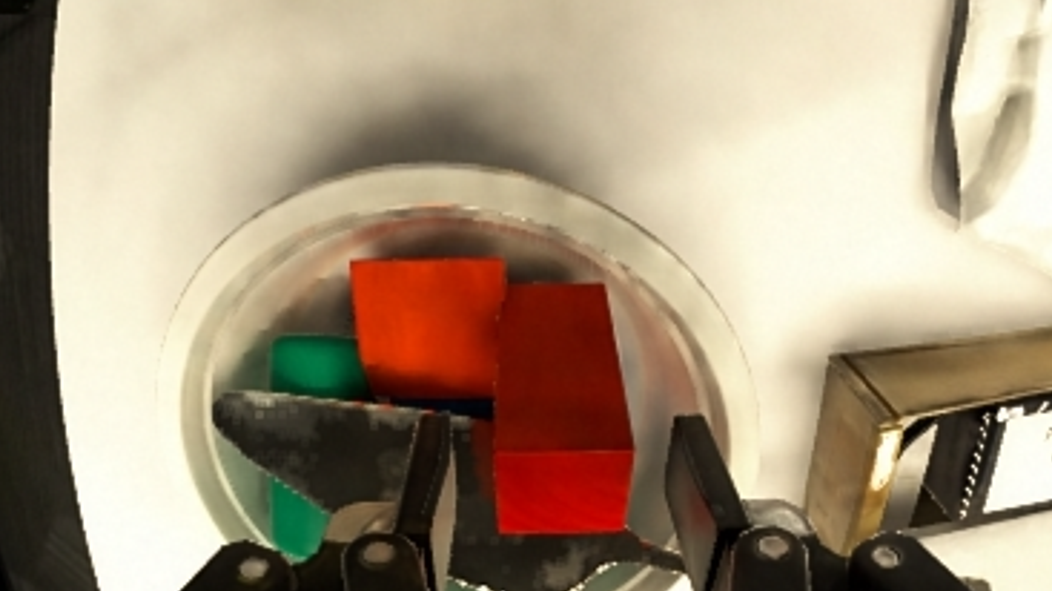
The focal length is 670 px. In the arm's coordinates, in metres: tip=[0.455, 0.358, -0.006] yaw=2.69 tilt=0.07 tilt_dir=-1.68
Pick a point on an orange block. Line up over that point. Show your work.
Orange block: pixel (422, 348)
Where the gripper would land: (557, 346)
Gap right in the image ≈ -0.035 m
Gap up in the image ≈ 0.005 m
Image right, in the arm's axes = (cos(yaw), sin(yaw)) = (cos(2.69), sin(2.69)) = (-0.900, 0.436)
Image up, in the arm's axes = (-sin(yaw), cos(yaw)) = (-0.436, -0.900)
Move = gap right · image right + gap up · image up = -0.035 · (-0.900, 0.436) + 0.005 · (-0.436, -0.900) = (0.029, -0.020) m
Target = tip + move = (0.455, 0.358) + (0.029, -0.020) = (0.484, 0.338) m
Length of the move = √(0.029² + (-0.020)²) = 0.035 m
Lined up before the move (within 0.02 m)? 0.035 ≥ 0.02, so no
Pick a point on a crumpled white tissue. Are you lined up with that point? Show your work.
Crumpled white tissue: pixel (1044, 38)
Where the gripper would land: (557, 346)
Gap right in the image ≈ 0.159 m
Gap up in the image ≈ 0.096 m
Image right, in the arm's axes = (cos(yaw), sin(yaw)) = (cos(2.69), sin(2.69)) = (-0.900, 0.436)
Image up, in the arm's axes = (-sin(yaw), cos(yaw)) = (-0.436, -0.900)
Move = gap right · image right + gap up · image up = 0.159 · (-0.900, 0.436) + 0.096 · (-0.436, -0.900) = (-0.185, -0.017) m
Target = tip + move = (0.455, 0.358) + (-0.185, -0.017) = (0.270, 0.341) m
Length of the move = √((-0.185)² + (-0.017)²) = 0.186 m
Lined up (within 0.02 m)? 0.186 ≥ 0.02, so no
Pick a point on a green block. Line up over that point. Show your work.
Green block: pixel (296, 357)
Where the gripper would land: (557, 346)
Gap right in the image ≈ -0.069 m
Gap up in the image ≈ 0.004 m
Image right, in the arm's axes = (cos(yaw), sin(yaw)) = (cos(2.69), sin(2.69)) = (-0.900, 0.436)
Image up, in the arm's axes = (-sin(yaw), cos(yaw)) = (-0.436, -0.900)
Move = gap right · image right + gap up · image up = -0.069 · (-0.900, 0.436) + 0.004 · (-0.436, -0.900) = (0.060, -0.034) m
Target = tip + move = (0.455, 0.358) + (0.060, -0.034) = (0.515, 0.324) m
Length of the move = √(0.060² + (-0.034)²) = 0.069 m
Lined up before the move (within 0.02 m)? 0.069 ≥ 0.02, so no
